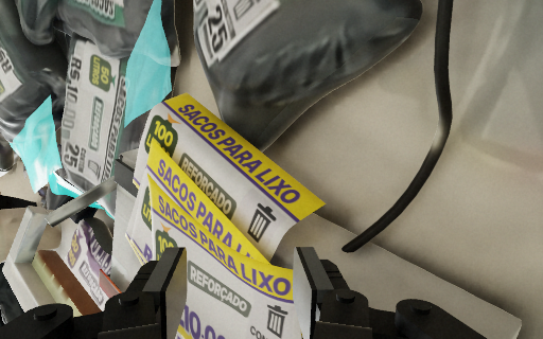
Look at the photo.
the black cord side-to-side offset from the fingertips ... right by 9.1 cm
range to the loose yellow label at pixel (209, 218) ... 23.9 cm
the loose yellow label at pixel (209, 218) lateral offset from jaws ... left by 1.9 cm
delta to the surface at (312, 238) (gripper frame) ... right by 4.0 cm, down by 1.7 cm, forward by 8.4 cm
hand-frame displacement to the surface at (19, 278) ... left by 16.8 cm, down by 7.1 cm, forward by 16.0 cm
